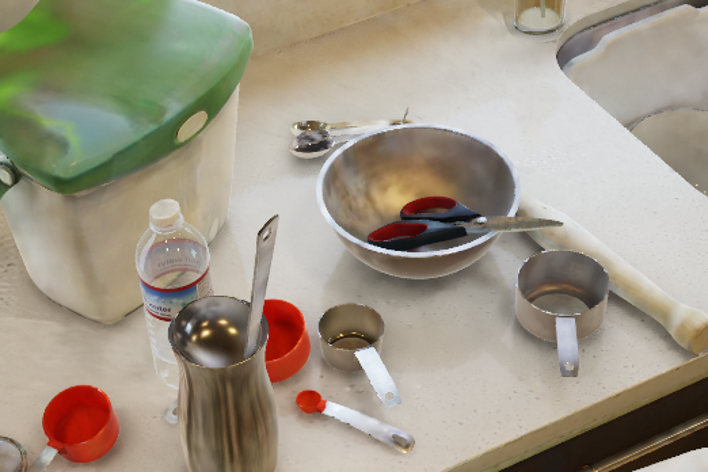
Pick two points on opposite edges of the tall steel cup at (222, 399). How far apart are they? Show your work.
Real size: about 8.0 cm
Edges: (176, 405), (273, 394)
Size in pixels = sqrt((273 - 176)^2 + (405 - 394)^2) = 98 px
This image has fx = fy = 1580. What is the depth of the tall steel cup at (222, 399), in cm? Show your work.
Distance from the camera = focal length * real size / size in pixels = 1580 * 8.0 / 98 = 129.0 cm
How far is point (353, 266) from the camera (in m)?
1.54
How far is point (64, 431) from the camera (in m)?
1.39
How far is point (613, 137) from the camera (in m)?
1.67
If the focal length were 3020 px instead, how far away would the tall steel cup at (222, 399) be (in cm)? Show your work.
Distance from the camera = focal length * real size / size in pixels = 3020 * 8.0 / 98 = 246.5 cm
